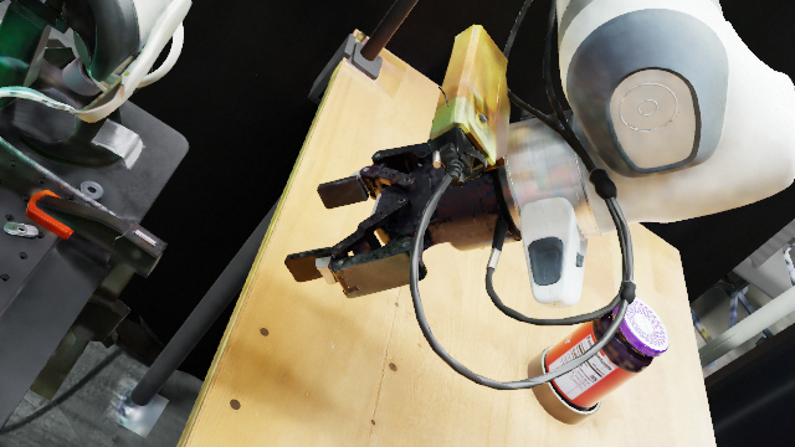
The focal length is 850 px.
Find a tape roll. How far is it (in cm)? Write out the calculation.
Location: (554, 405)
Endpoints: (534, 394), (591, 415)
Span in the image = √((591 - 534)² + (415 - 394)²) = 61 px
Physical span ≈ 6.2 cm
Distance = focal length · physical span / span in the image = 850 · 6.2 / 61 = 86.4 cm
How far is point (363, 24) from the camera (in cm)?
117.0
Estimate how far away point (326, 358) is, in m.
0.743
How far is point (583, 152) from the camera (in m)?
0.525
